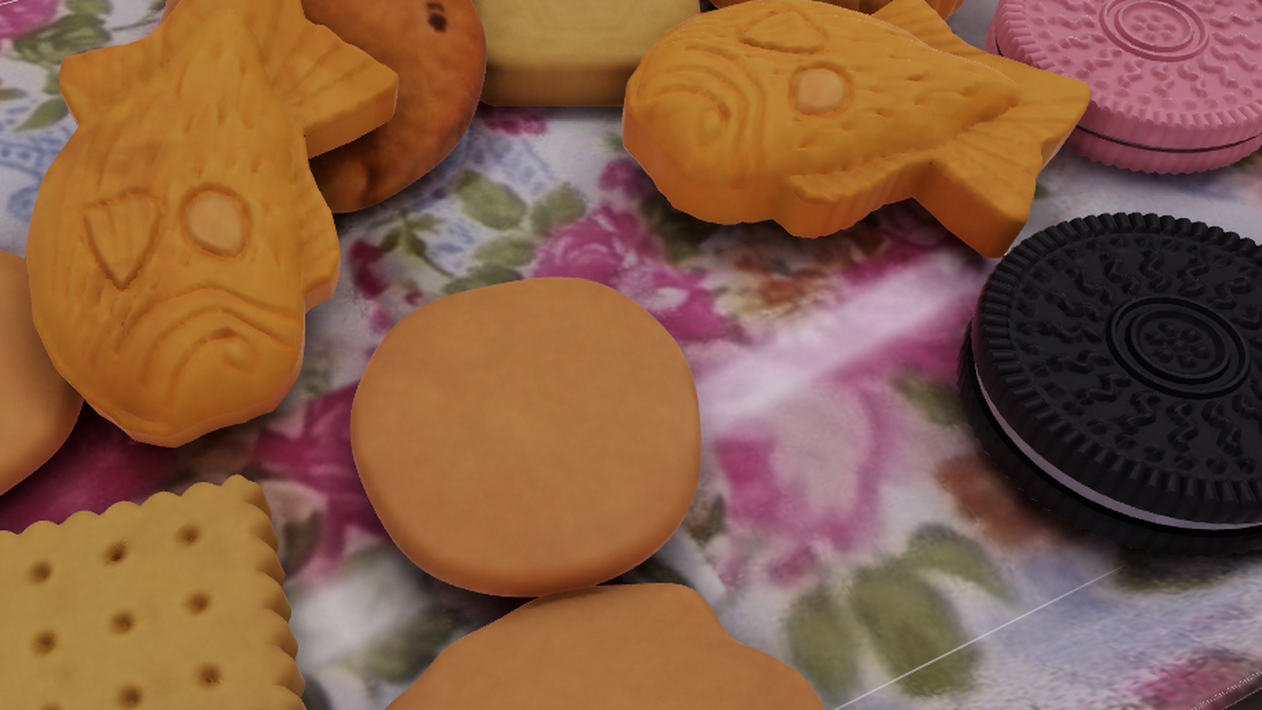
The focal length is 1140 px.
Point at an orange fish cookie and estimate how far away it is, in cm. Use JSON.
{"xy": [178, 347], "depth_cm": 12.9}
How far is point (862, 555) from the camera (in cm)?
13.5
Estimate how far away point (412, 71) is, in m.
0.157
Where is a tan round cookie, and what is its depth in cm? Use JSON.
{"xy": [489, 388], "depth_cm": 13.4}
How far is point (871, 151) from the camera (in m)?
0.151
